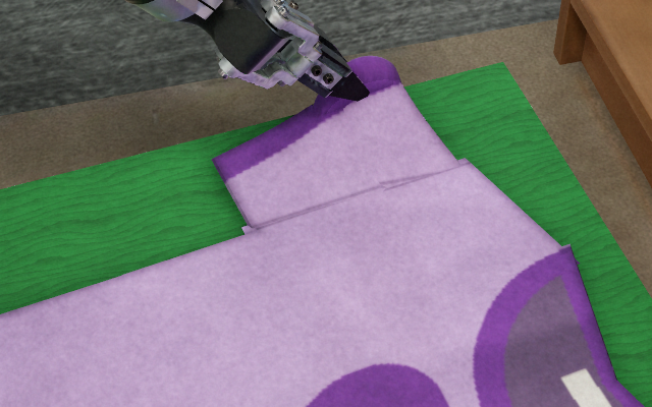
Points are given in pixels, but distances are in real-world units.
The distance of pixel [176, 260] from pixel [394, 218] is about 11.3 cm.
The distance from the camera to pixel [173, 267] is 56.2 cm.
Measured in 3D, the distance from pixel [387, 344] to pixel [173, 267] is 11.5 cm.
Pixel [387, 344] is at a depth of 52.8 cm.
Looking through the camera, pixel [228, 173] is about 59.4 cm away.
